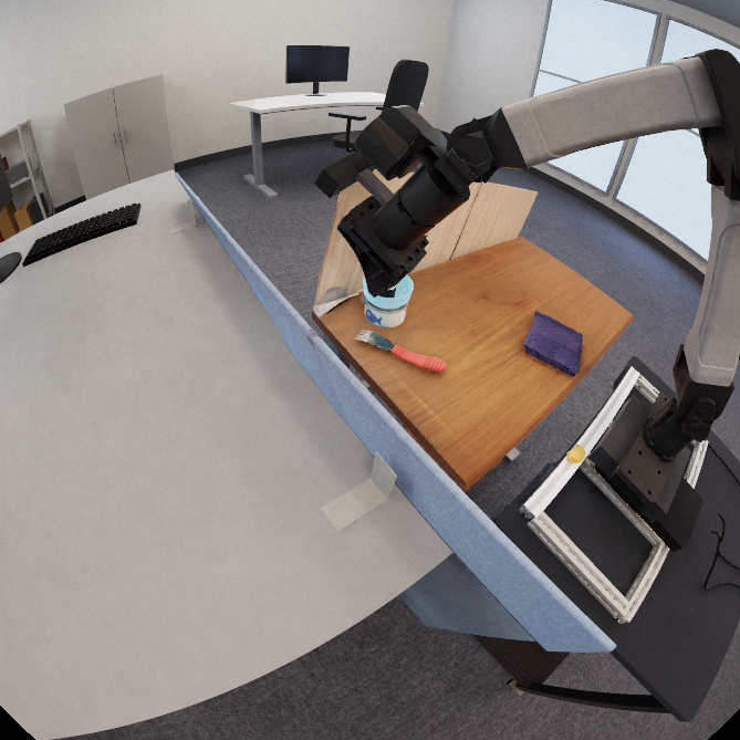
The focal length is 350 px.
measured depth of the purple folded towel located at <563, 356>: 0.507 m
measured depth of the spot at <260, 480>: 0.348 m
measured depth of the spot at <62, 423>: 0.350 m
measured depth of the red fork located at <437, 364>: 0.473 m
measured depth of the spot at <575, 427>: 1.287 m
